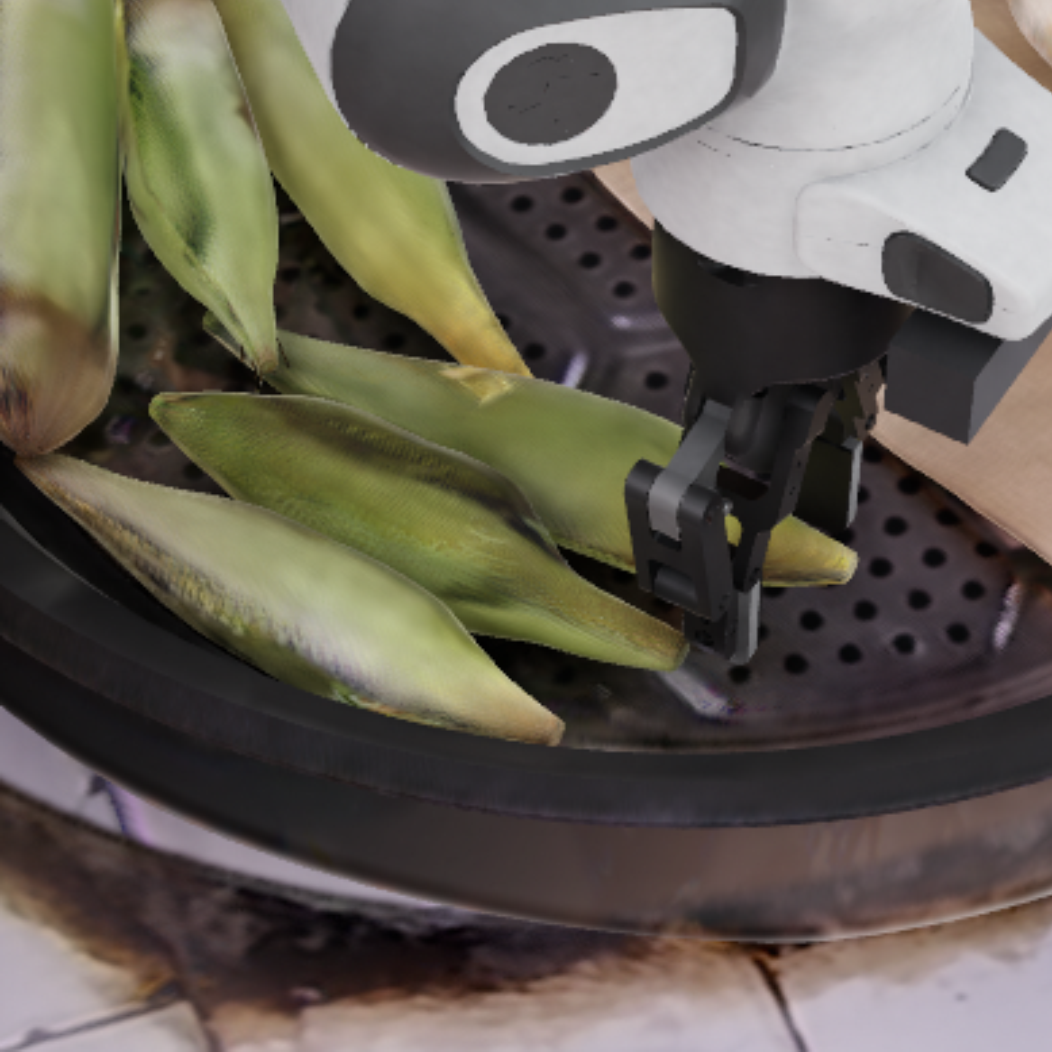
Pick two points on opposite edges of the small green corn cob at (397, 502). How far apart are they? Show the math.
True size ~ 17.1 cm
Edge pixels: (204, 392), (681, 664)
Size in the image = sqrt((681 - 204)**2 + (664 - 392)**2) = 549 px
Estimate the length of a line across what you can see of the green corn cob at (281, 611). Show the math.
True size ~ 4.3 cm
Edge pixels: (255, 664), (321, 532)
Size in the image = sqrt((321 - 255)**2 + (664 - 532)**2) = 148 px
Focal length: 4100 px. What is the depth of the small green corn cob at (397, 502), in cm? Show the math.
Distance = focal length * true size / size in the image = 4100 * 17.1 / 549 = 127.7 cm
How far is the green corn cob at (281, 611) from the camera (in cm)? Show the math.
Distance = focal length * true size / size in the image = 4100 * 4.3 / 148 = 119.1 cm
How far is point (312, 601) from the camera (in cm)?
118.8
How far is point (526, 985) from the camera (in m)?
1.144
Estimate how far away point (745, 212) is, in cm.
105.1
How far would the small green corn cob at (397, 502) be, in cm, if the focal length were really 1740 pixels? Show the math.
Distance = focal length * true size / size in the image = 1740 * 17.1 / 549 = 54.2 cm
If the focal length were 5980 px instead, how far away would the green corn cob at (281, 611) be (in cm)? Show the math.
Distance = focal length * true size / size in the image = 5980 * 4.3 / 148 = 173.7 cm
